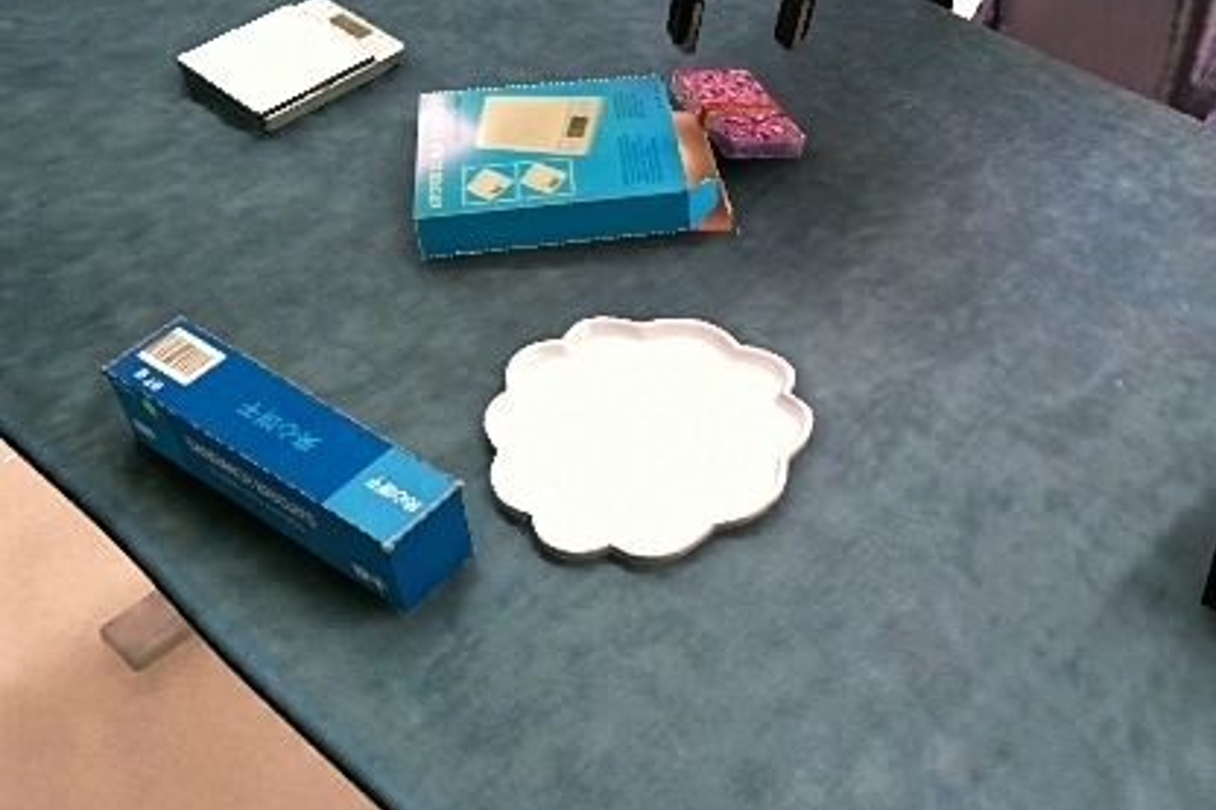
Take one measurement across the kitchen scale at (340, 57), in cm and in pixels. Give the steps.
Actual size ≈ 12.6 cm
Edge pixels: (216, 99), (367, 23)
Apparent size = sqrt((367 - 216)^2 + (99 - 23)^2) = 169 px
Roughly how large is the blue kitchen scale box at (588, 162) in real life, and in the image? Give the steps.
Actual size ≈ 20.1 cm
Edge pixels: (415, 176), (712, 152)
Apparent size = sqrt((712 - 415)^2 + (176 - 152)^2) = 298 px
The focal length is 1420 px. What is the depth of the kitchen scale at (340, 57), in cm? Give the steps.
Depth = focal length * actual size / apparent size = 1420 * 12.6 / 169 = 105.9 cm
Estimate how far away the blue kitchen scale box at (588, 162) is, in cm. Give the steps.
Depth = focal length * actual size / apparent size = 1420 * 20.1 / 298 = 95.8 cm
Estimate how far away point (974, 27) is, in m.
1.07
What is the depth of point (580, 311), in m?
0.87
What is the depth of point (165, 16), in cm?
108.6
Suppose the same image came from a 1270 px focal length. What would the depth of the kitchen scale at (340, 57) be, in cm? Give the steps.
Depth = focal length * actual size / apparent size = 1270 * 12.6 / 169 = 94.7 cm
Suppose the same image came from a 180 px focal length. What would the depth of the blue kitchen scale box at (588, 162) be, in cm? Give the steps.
Depth = focal length * actual size / apparent size = 180 * 20.1 / 298 = 12.1 cm
